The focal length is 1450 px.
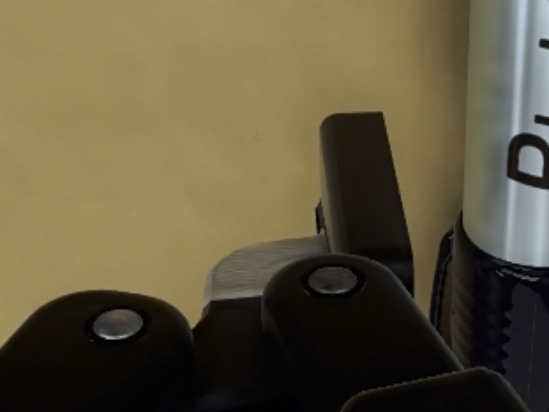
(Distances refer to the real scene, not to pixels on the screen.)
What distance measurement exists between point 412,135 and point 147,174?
0.04 metres

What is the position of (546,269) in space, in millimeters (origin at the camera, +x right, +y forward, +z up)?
(36, 190, -8)

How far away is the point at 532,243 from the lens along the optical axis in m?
0.19

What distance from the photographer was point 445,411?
0.327 ft

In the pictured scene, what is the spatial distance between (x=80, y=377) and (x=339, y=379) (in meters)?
0.02

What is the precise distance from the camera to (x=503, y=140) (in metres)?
0.18

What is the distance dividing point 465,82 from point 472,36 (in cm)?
2.0

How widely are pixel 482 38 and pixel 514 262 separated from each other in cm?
3.2

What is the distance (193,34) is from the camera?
0.647ft

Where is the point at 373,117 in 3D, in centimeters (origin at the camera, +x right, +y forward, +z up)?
(1.1, 16.2, 1.0)

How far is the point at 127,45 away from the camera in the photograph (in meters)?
0.20

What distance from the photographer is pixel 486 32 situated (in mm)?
178

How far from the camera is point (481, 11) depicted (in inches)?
6.99

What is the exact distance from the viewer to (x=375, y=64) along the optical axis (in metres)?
0.20

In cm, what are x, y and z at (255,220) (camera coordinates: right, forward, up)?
(-0.3, 21.5, -0.2)

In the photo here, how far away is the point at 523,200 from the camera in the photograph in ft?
0.61
